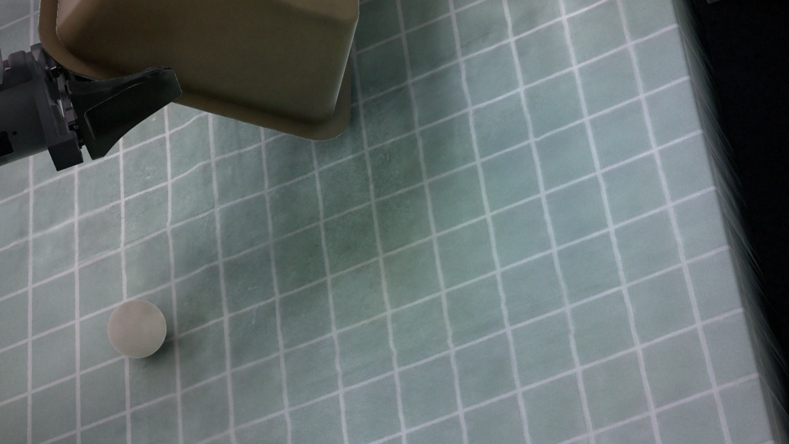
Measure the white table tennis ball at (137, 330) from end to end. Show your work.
Physical size ≈ 4.0 cm
Edges: (137, 299), (137, 358)
Apparent size = 358 − 299 = 59 px
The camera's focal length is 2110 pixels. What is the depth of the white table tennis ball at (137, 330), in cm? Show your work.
Depth = focal length × physical size / apparent size = 2110 × 4.0 / 59 = 143.1 cm
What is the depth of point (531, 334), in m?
1.324
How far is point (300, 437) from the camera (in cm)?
135.9
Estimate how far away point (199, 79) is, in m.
1.439
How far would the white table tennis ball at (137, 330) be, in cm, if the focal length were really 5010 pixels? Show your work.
Depth = focal length × physical size / apparent size = 5010 × 4.0 / 59 = 339.7 cm
